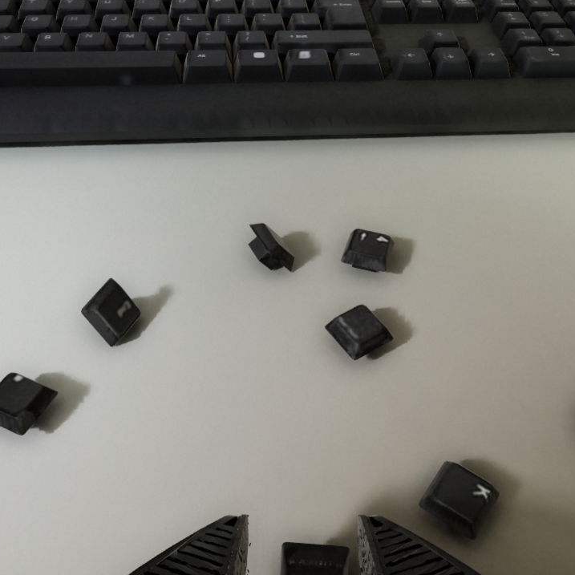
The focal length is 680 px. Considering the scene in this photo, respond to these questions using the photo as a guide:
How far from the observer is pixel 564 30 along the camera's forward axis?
0.344 m

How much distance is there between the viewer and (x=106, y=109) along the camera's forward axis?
30.5cm

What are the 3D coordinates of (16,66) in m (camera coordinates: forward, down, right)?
(0.305, -0.098, -0.121)

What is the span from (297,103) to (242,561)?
0.214 metres

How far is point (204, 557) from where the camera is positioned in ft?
0.469

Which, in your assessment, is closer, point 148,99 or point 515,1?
point 148,99

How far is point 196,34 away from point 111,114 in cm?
6.8

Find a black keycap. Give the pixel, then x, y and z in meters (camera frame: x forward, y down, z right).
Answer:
(111, 313), at (0.236, 0.009, -0.061)

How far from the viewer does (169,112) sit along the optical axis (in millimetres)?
306

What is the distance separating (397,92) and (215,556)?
9.29 inches

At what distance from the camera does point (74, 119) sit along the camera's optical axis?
11.94 inches

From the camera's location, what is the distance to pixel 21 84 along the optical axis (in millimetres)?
308

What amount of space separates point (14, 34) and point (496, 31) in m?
0.242

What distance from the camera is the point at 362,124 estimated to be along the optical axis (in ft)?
1.027

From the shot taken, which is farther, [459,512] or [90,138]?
[90,138]

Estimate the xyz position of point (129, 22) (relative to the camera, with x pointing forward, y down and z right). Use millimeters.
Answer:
(338, -132, -78)

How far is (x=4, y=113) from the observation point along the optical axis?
301 mm

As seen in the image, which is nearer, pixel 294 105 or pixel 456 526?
pixel 456 526
